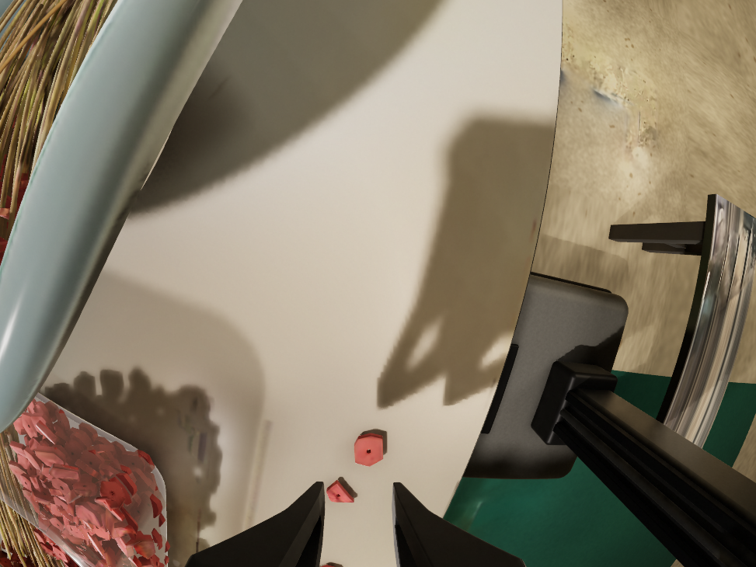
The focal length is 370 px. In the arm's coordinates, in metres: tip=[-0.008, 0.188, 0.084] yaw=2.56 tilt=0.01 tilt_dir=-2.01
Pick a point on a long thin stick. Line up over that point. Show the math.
Long thin stick: at (100, 1)
Going straight down, the gripper lands at: (359, 450)
Gap right in the picture ~ -0.129 m
Gap up in the picture ~ 0.218 m
Picture right, in the arm's axes = (cos(yaw), sin(yaw)) = (cos(2.56), sin(2.56)) = (-0.836, 0.549)
Picture up, in the arm's axes = (-sin(yaw), cos(yaw)) = (-0.549, -0.836)
Move = gap right * picture right + gap up * picture up = -0.129 * (-0.836, 0.549) + 0.218 * (-0.549, -0.836) = (-0.012, -0.253) m
New position = tip + move = (-0.008, 0.188) + (-0.012, -0.253) = (-0.020, -0.065) m
Length of the move = sqrt((-0.012)**2 + (-0.253)**2) = 0.253 m
Lined up already (within 0.02 m)? 0.253 >= 0.02, so no
